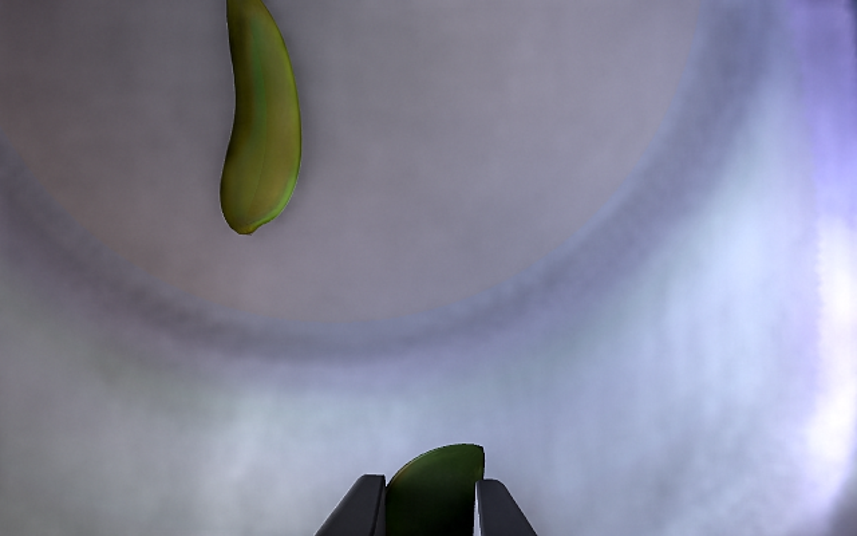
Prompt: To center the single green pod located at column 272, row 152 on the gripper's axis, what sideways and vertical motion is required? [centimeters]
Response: Left: 2.9 centimeters; up: 2.3 centimeters.

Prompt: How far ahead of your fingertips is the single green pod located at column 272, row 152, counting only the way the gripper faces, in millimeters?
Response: Around 65 millimeters.

